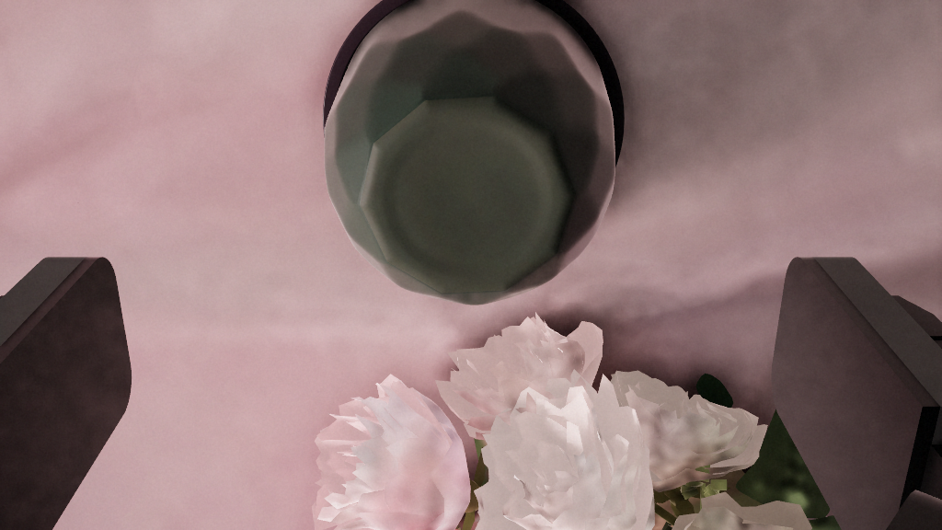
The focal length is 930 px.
Input: Should the TCP slide left or right to align with the surface at x=53, y=93?
Output: left
Input: Aligning with the surface at x=235, y=326. Lateral correction? Vertical correction? No need to be exact. Write numbers in words.
Output: left seven centimetres, down eight centimetres
Input: How far in front of the end effector tip, along its axis, is the surface at x=235, y=326? No need to be exact. Write numbers in words.
Output: fifteen centimetres
Input: How far away from the fingertips is the surface at x=462, y=219? No need to be exact. Write numbers in words.
Output: eight centimetres
